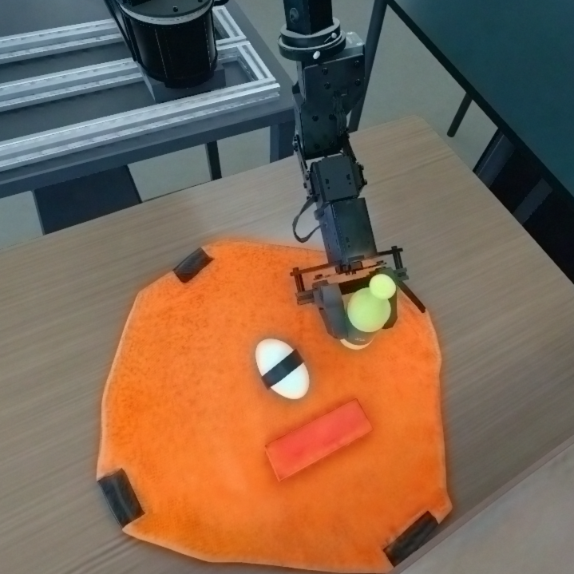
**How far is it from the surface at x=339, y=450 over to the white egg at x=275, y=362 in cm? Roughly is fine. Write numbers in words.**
Nine centimetres

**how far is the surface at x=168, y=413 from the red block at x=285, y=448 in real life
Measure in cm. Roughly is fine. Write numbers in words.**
Ten centimetres

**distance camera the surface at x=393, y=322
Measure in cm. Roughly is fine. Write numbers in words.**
Thirty-four centimetres

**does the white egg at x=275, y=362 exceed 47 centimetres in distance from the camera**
No

